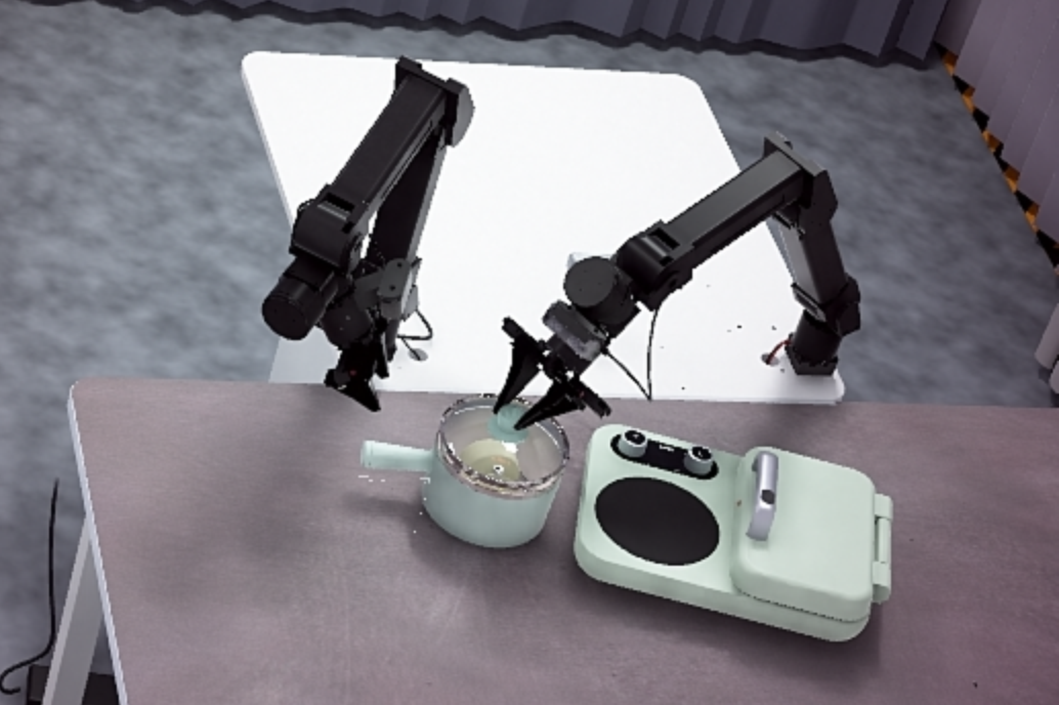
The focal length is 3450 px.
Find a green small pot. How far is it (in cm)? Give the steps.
Position in the image: (478, 517)
Endpoints: (360, 458), (546, 516)
Size in pixels = √((546 - 360)² + (516 - 458)²) = 195 px
Real size ≈ 23.2 cm
Distance = focal length × real size / size in pixels = 3450 × 23.2 / 195 = 410.5 cm
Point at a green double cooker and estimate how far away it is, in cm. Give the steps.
Position in the image: (730, 550)
Endpoints: (581, 487), (891, 567)
Size in pixels = √((891 - 581)² + (567 - 487)²) = 320 px
Real size ≈ 37.8 cm
Distance = focal length × real size / size in pixels = 3450 × 37.8 / 320 = 407.5 cm
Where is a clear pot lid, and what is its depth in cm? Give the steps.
Position in the image: (541, 447)
Endpoints: (438, 429), (569, 453)
Size in pixels = √((569 - 438)² + (453 - 429)²) = 133 px
Real size ≈ 15.8 cm
Distance = focal length × real size / size in pixels = 3450 × 15.8 / 133 = 409.8 cm
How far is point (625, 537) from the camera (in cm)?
406.2
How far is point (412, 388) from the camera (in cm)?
427.7
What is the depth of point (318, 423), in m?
4.185
